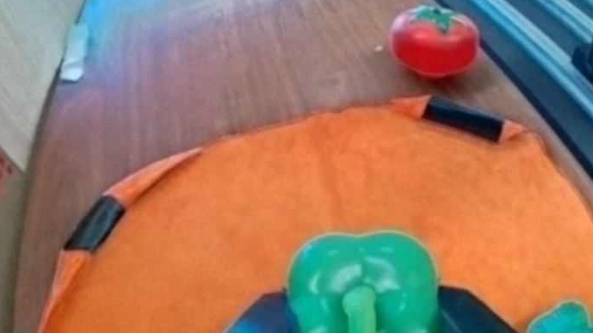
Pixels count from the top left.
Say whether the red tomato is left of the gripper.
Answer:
no
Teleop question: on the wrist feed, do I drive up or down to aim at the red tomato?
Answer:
up
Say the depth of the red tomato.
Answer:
24.6 cm
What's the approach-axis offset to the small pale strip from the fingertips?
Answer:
24.9 cm
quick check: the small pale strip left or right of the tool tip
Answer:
left
